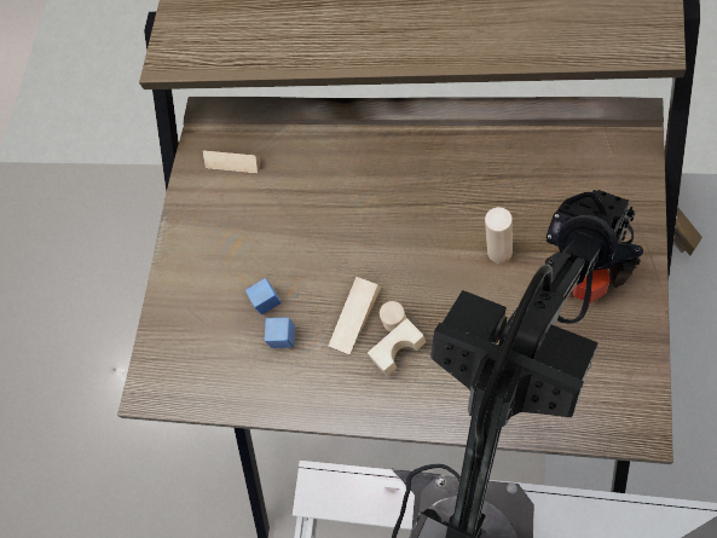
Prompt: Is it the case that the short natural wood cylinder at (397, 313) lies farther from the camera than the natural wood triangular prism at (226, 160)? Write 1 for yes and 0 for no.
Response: 0

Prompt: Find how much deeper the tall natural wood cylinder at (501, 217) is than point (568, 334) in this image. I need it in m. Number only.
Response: 0.326

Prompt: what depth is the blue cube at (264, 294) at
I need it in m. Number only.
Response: 0.956

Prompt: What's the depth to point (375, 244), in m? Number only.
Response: 0.986

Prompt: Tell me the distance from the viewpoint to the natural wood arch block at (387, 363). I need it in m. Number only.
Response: 0.897

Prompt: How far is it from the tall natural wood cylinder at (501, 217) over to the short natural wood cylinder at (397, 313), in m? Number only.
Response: 0.162

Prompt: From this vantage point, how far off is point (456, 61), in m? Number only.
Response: 0.908

